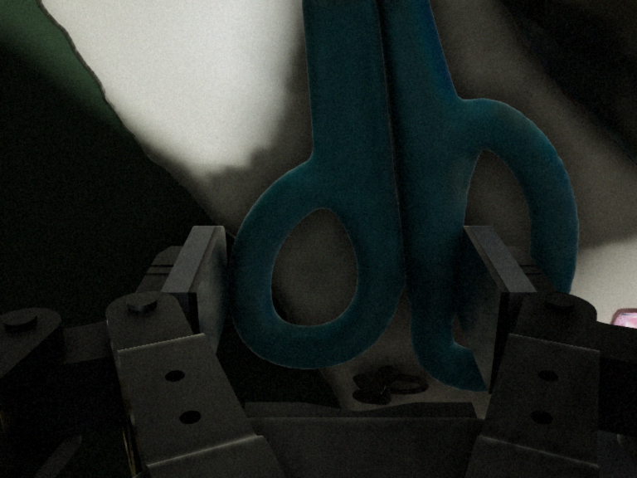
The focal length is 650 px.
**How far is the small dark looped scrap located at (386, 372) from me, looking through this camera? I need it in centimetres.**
18.8 cm.

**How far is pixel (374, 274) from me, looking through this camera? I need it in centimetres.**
15.0 cm.

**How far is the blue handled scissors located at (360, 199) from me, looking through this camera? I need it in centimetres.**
14.3 cm.

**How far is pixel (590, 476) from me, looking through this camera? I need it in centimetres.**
6.2 cm.

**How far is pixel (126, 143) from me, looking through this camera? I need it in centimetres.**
16.4 cm.

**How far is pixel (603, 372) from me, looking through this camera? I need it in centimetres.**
10.5 cm.

